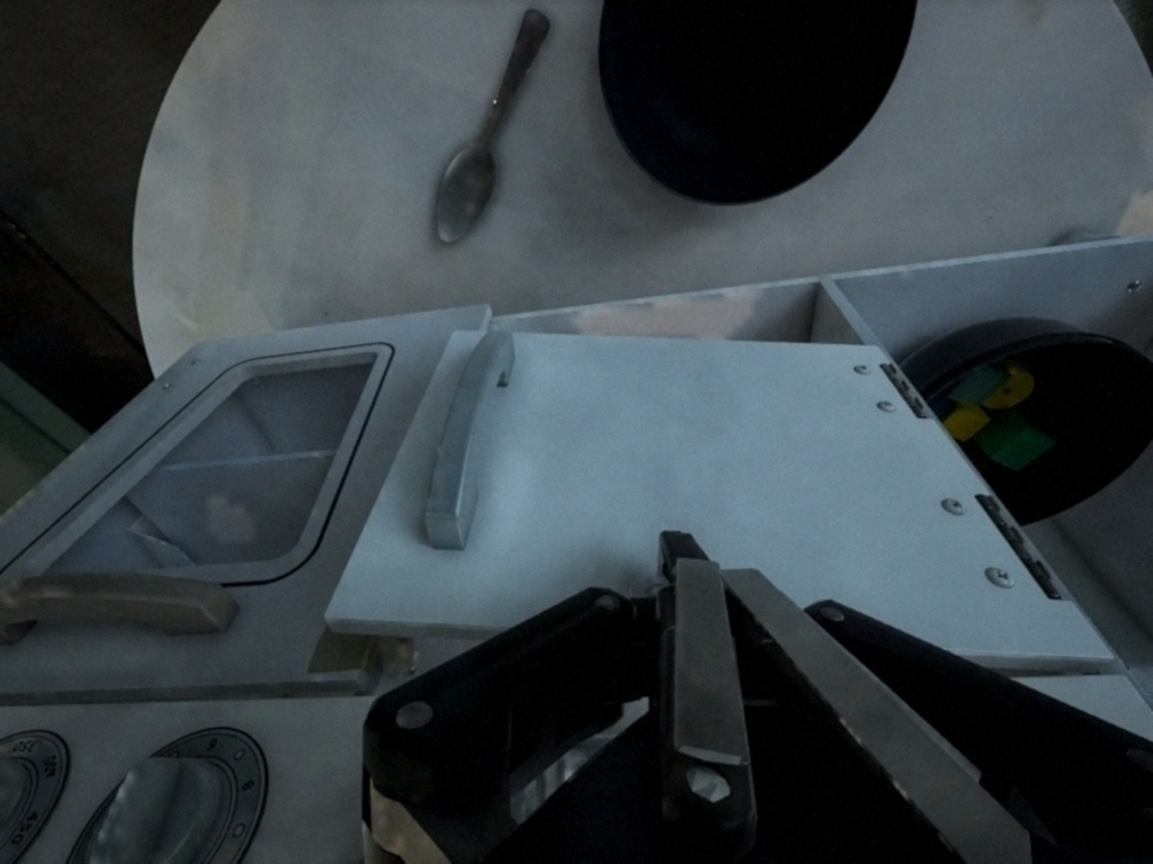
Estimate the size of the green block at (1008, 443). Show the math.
True size ≈ 4.7 cm
Edge pixels: (993, 460), (1033, 419)
Size in pixels = √((1033 − 993)² + (460 − 419)²) = 57 px
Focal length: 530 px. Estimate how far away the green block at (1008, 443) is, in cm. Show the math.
Distance = focal length × true size / size in pixels = 530 × 4.7 / 57 = 43.7 cm
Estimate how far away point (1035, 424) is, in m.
0.41
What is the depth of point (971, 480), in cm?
21.6
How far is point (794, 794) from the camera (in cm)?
7.2
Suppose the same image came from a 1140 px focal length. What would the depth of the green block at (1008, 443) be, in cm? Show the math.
Distance = focal length × true size / size in pixels = 1140 × 4.7 / 57 = 94.0 cm
